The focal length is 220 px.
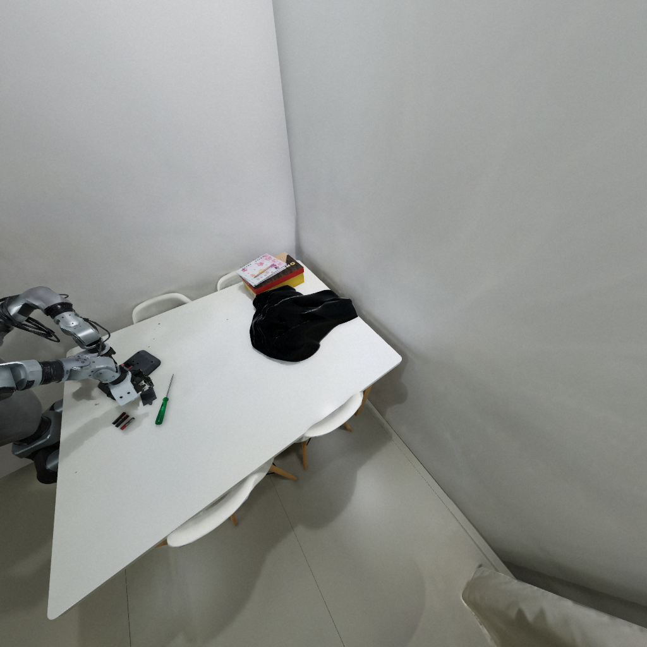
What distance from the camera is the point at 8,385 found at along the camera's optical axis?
45.9 centimetres

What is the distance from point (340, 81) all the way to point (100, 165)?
83.2 centimetres

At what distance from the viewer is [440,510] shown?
3.852 ft

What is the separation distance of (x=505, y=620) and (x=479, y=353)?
999 millimetres

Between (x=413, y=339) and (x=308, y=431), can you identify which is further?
(x=413, y=339)

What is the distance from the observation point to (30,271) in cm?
79.2

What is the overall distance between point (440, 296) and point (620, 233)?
35.4 centimetres

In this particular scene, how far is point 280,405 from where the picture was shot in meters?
0.785

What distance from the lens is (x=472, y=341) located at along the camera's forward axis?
654 millimetres

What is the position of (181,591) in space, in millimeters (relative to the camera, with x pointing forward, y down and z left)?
(1001, 1245, 663)

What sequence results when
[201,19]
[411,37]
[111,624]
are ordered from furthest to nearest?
1. [111,624]
2. [201,19]
3. [411,37]

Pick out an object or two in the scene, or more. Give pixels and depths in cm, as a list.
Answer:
- spiral notebook [251,272]: 109.1 cm
- shoe box lid [290,270]: 112.6 cm
- chair [198,524]: 57.2 cm
- black garment [278,312]: 92.1 cm

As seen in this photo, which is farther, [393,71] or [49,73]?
[49,73]

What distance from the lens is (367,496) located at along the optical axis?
47.86 inches

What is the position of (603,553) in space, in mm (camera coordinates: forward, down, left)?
(606, 647, -789)

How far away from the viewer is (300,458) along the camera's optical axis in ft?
4.378

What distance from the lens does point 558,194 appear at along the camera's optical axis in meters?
0.384

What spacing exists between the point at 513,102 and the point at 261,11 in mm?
911
